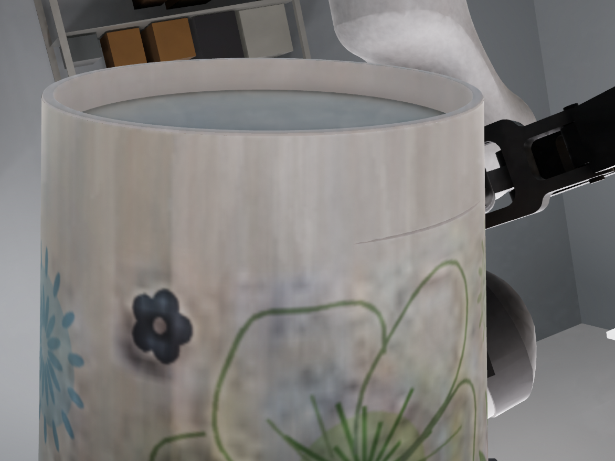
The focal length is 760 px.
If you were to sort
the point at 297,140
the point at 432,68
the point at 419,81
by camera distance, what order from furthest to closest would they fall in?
the point at 432,68 > the point at 419,81 > the point at 297,140

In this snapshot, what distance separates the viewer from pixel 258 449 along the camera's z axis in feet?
0.25

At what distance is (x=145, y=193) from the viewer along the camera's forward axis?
71 millimetres

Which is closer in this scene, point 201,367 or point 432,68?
point 201,367

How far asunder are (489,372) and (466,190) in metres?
0.27

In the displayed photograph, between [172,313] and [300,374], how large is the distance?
14 mm

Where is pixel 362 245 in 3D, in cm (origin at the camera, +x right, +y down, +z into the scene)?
(0.5, 0.1, 7.2)

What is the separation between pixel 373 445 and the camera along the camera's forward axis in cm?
7.8

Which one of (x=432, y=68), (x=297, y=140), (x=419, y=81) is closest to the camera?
(x=297, y=140)

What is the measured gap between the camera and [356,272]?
73mm

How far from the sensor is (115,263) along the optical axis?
2.92 inches

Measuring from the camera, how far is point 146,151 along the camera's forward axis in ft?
0.23

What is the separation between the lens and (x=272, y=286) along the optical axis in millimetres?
71

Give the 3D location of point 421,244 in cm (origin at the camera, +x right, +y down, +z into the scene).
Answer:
(1.1, 0.1, 7.6)

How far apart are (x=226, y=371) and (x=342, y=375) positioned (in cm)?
1.1

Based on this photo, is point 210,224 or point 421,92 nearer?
point 210,224

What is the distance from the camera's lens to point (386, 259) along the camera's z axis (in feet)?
0.24

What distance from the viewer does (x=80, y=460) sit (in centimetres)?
8.3

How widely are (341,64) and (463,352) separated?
49mm

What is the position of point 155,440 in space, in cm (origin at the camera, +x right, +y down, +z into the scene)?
(-1.5, 2.1, 7.7)
